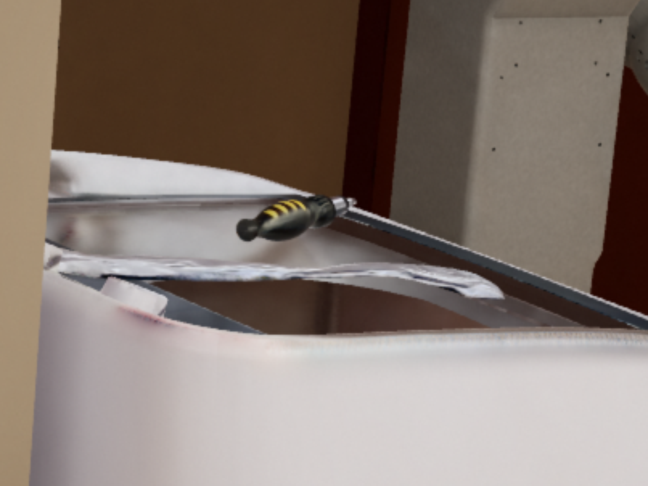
The distance of the surface at (x=505, y=184) from the plastic bag at (x=222, y=269) is about 0.89 m.
As far as I can tell, the surface at (x=312, y=200) is 2.52 m from the camera.
As far as I can tell, the plastic bag at (x=222, y=269) is 2.26 m from the camera.
The surface at (x=505, y=184) has a depth from the camera of 3.10 m.
The distance separating the surface at (x=447, y=18) and the surface at (x=545, y=214) is roughly 0.23 m.
Subtracting the depth of the surface at (x=340, y=205) from that of the surface at (x=488, y=68) gives 0.50 m.
In this image, the depth of the surface at (x=306, y=164) is roughly 4.20 m.
